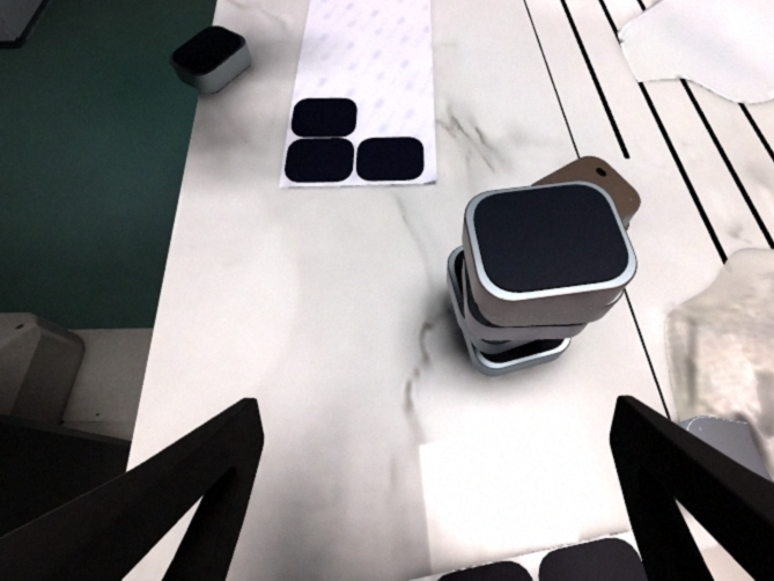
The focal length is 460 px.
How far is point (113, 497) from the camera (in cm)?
6.8
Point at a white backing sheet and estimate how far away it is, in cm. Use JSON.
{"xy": [392, 27], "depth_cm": 42.9}
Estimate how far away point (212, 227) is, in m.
0.328
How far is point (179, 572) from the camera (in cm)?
8.7
